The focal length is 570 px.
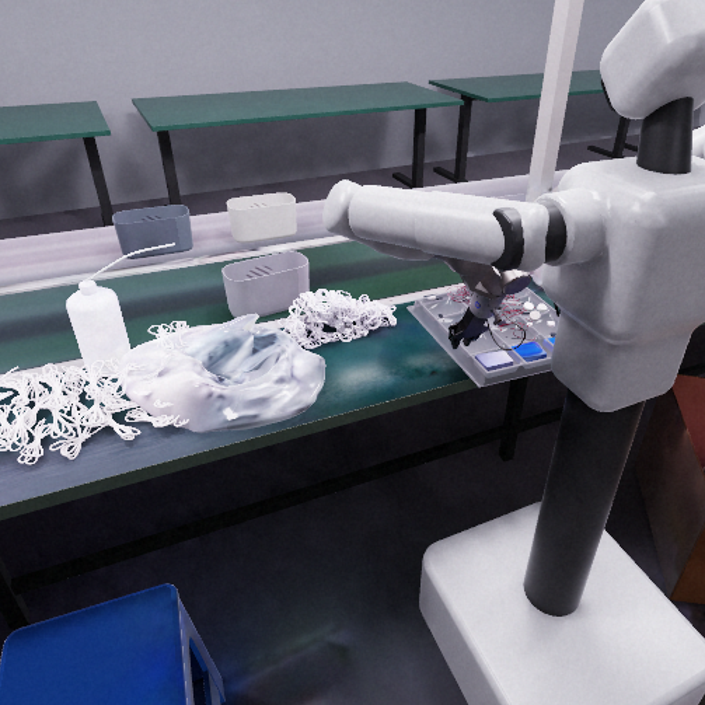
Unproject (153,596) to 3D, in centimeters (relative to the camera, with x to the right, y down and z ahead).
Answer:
(-36.8, 45.4, 113.8)

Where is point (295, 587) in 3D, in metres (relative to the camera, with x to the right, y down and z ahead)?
(-0.151, 0.646, 1.642)

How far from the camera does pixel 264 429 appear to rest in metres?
1.093

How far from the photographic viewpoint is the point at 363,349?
1.301 meters

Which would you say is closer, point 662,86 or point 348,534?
point 662,86

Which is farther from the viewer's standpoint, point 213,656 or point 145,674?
point 213,656

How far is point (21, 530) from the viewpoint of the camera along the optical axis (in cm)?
183.9

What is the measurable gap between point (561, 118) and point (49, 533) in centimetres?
187.5

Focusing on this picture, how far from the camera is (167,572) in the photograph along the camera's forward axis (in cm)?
169.9

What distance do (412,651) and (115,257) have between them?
1358mm

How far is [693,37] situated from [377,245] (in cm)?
51.0

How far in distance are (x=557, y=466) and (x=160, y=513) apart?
129.9 centimetres

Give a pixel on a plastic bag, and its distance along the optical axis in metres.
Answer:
(205,380), 1.121 metres

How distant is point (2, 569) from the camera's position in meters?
1.481

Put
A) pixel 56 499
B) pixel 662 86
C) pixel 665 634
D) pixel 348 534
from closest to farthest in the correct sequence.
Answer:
1. pixel 662 86
2. pixel 56 499
3. pixel 665 634
4. pixel 348 534

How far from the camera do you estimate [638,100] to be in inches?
27.65

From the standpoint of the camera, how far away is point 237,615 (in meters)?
1.584

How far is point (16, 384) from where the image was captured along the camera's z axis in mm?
1152
